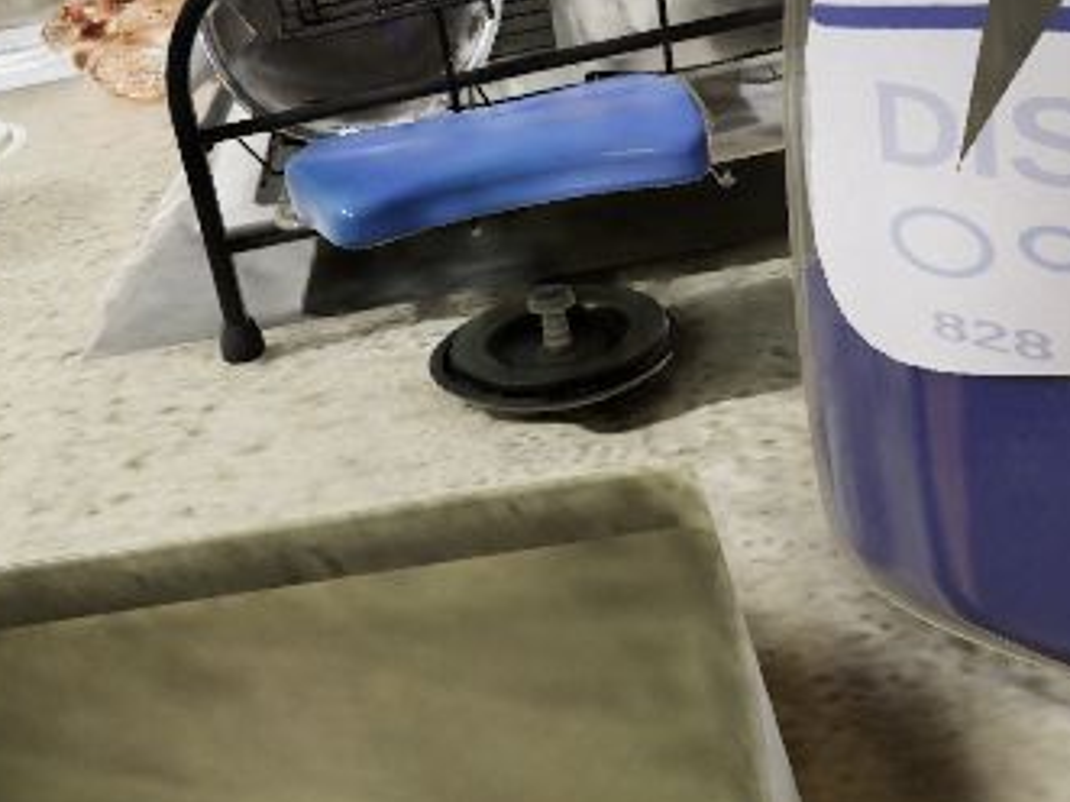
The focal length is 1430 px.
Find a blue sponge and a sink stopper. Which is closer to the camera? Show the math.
Blue sponge: at (450, 173), depth ≈ 38.4 cm
Sink stopper: at (612, 344), depth ≈ 45.0 cm
Compare the depths: 38.4 < 45.0
Closer: blue sponge
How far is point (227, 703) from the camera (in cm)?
43.2
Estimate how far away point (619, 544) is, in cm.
40.3
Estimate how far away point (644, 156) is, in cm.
37.4
